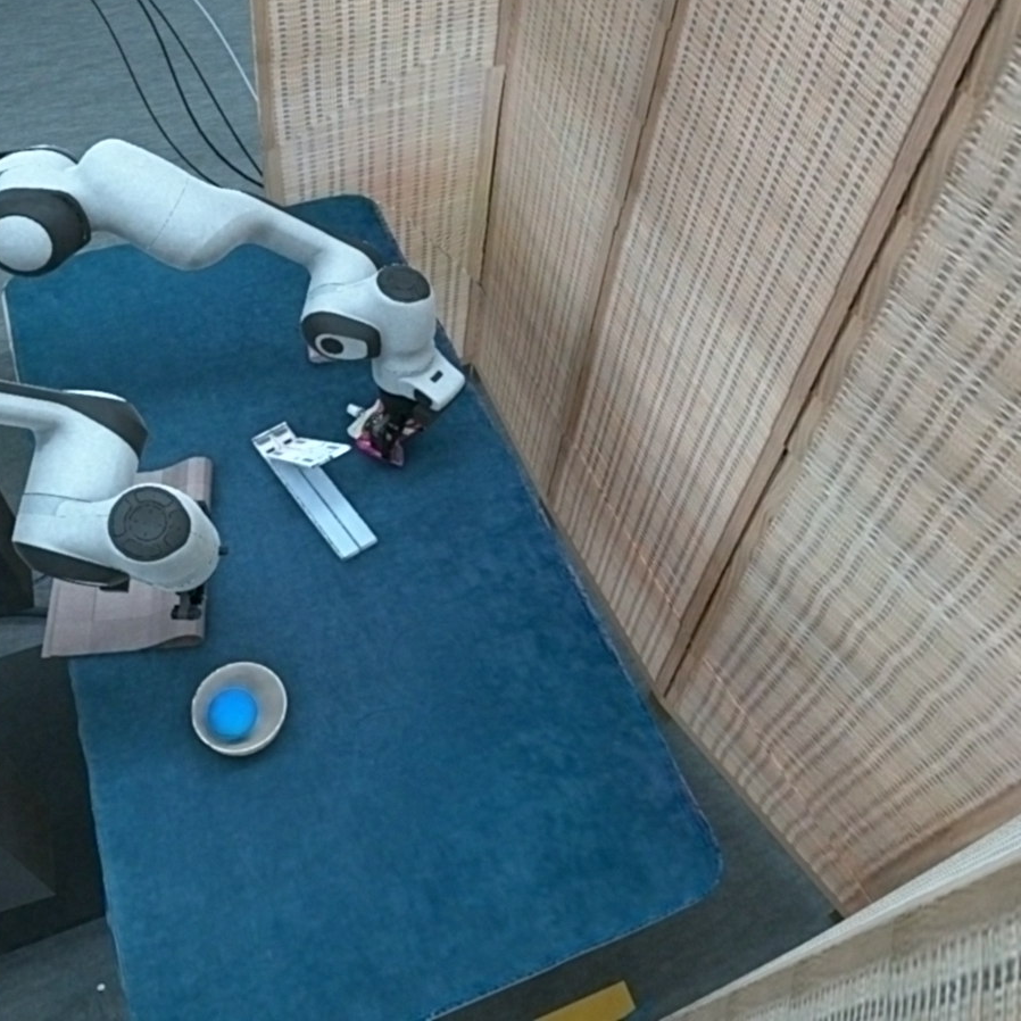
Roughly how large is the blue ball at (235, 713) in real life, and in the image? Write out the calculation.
Real span ≈ 6.3 cm
Endpoints: (206, 713), (258, 713)
Span in pixels = 258 - 206 = 52 px
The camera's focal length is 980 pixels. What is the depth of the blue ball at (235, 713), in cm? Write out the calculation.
Distance = focal length · real span / span in pixels = 980 · 6.3 / 52 = 118.7 cm
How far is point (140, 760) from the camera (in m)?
1.237
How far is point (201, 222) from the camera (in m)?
1.177
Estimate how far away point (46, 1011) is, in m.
1.671
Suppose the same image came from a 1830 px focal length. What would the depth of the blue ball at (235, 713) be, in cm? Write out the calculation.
Distance = focal length · real span / span in pixels = 1830 · 6.3 / 52 = 221.7 cm
